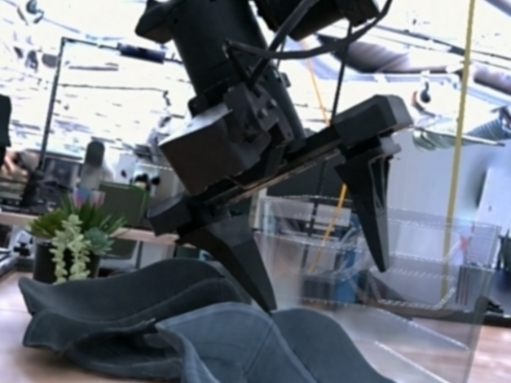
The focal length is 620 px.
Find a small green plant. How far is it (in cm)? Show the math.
Position in the image: (84, 221)
Edge pixels: (39, 215), (100, 261)
Size in pixels = sqrt((100 - 39)**2 + (261 - 215)**2) = 76 px
Real size ~ 9.1 cm
Distance from the camera = focal length * real size / size in pixels = 620 * 9.1 / 76 = 74.2 cm
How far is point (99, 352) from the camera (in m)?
0.436
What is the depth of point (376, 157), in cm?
34.9
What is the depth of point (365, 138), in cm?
36.4
